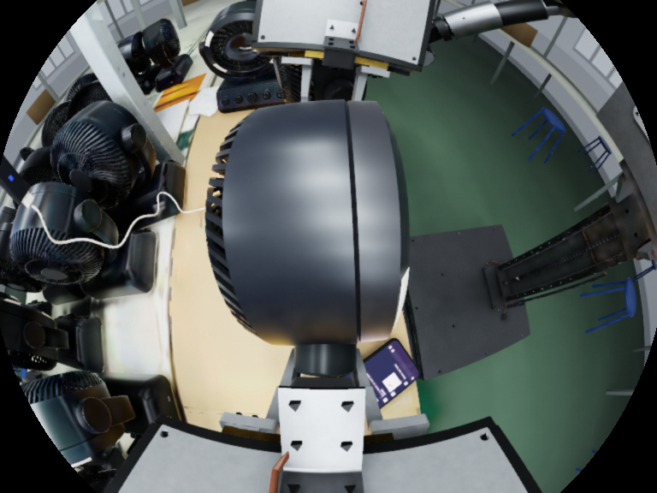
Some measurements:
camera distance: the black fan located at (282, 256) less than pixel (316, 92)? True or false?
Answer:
true
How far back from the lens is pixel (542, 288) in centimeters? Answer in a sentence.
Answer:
The range from the camera to pixel (542, 288) is 49.0 cm.
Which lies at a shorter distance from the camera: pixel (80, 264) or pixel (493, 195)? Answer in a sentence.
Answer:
Between pixel (80, 264) and pixel (493, 195), the one closer to the camera is pixel (80, 264).
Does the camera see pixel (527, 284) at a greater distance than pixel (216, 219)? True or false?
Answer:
true
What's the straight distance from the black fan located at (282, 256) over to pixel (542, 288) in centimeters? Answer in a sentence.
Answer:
The 3D distance between the black fan located at (282, 256) and pixel (542, 288) comes to 79.2 cm.
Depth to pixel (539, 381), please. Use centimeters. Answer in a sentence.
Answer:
Pixel (539, 381) has a depth from the camera of 87.7 cm.
